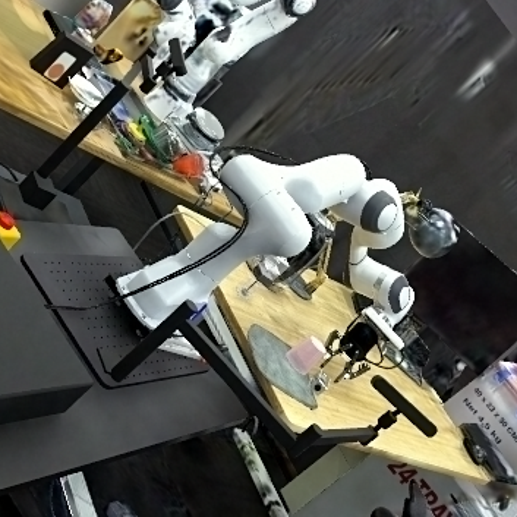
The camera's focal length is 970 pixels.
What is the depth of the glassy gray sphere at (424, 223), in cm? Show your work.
Actual size ~ 13.5 cm
Opposite edges: (408, 229), (453, 215)
Apparent size = sqrt((453 - 408)**2 + (229 - 215)**2) = 47 px
Depth = focal length * actual size / apparent size = 970 * 13.5 / 47 = 278.6 cm
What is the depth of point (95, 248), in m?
2.340
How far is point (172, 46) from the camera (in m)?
2.448
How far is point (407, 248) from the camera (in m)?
3.751
